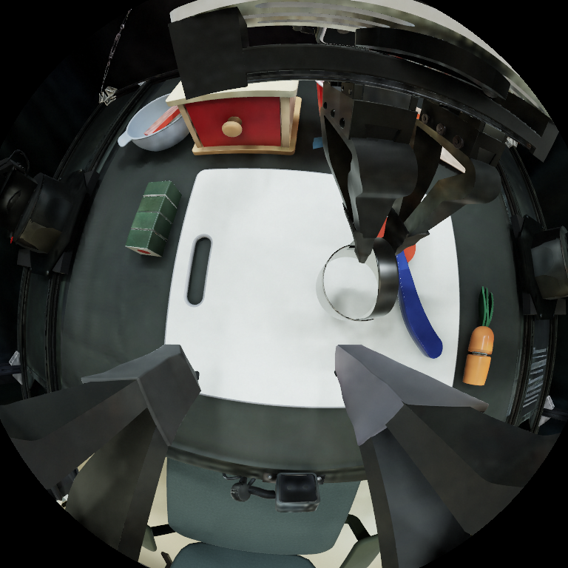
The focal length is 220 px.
Operator: How would the gripper need to translate, in its own coordinates, for its tips to touch the green block at (154,242)? A rough figure will do.
Robot: Left 0.14 metres, up 0.04 metres, forward 0.16 metres.
Operator: Gripper fingertips — closer to the metal cylinder at (388,274) or the orange toy carrot at (479,334)?
Robot: The metal cylinder.
Operator: What distance lies between point (86,286) and the tips of the gripper? A rough figure will do.
Robot: ~0.34 metres.
Operator: What planar nudge makes the fingers point straight at point (339,183)? A rough figure will do.
Robot: Right 0.03 metres, up 0.07 metres.
Operator: Would moving the gripper 0.053 metres in its pointing direction leave it still before point (276,83)?
Robot: Yep.
Operator: Going by the picture from the wrist, should the gripper shift up or shift down to point at point (276,83)?
Robot: Up.
